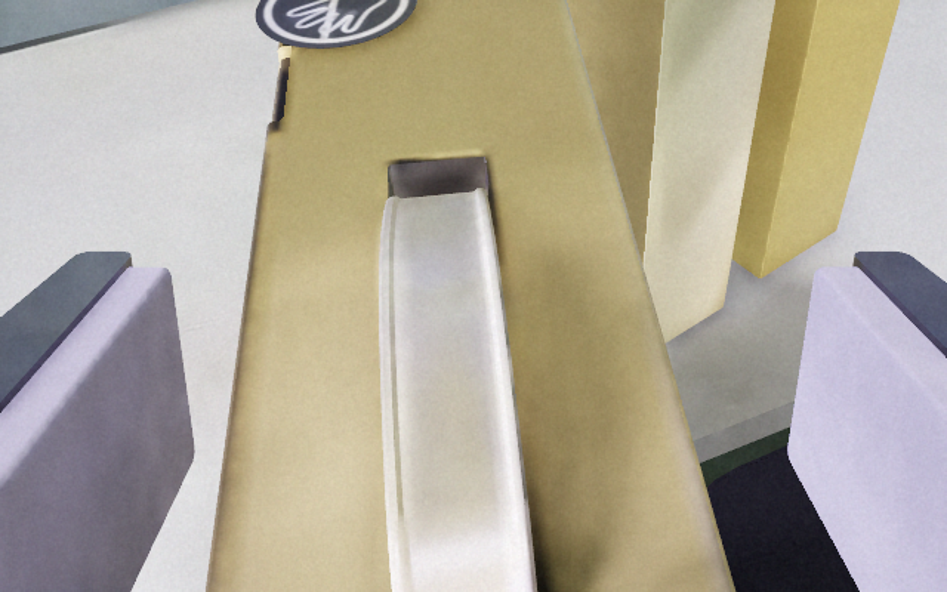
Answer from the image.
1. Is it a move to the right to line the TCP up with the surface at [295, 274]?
nope
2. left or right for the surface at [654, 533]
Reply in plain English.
The surface at [654, 533] is positioned to the gripper's right.
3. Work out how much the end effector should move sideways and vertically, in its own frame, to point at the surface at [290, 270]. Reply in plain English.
The alignment correction needed for the surface at [290, 270] in the gripper's own frame is 3 centimeters to the left and 3 centimeters down.
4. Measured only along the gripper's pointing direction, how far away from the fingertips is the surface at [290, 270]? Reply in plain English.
In the gripper's forward direction, the gap from the tips to the surface at [290, 270] measures 9 centimeters.
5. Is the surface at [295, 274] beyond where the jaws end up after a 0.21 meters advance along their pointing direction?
nope
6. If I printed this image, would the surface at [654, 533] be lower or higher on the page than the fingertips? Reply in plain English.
The surface at [654, 533] is lower in the image.
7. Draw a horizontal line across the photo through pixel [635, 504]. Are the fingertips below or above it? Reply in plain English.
In the photo, the fingertips are above pixel [635, 504].
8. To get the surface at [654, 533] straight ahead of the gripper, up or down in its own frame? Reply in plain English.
In the tool frame, the vertical direction toward the surface at [654, 533] is down.
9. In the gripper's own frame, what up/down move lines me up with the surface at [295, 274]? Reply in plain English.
The up/down move of the end effector in its own frame that lines it up with the surface at [295, 274] is 3 centimeters down.
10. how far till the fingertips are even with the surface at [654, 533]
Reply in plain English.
In the gripper's forward direction, the gap from the tips to the surface at [654, 533] measures 4 centimeters.
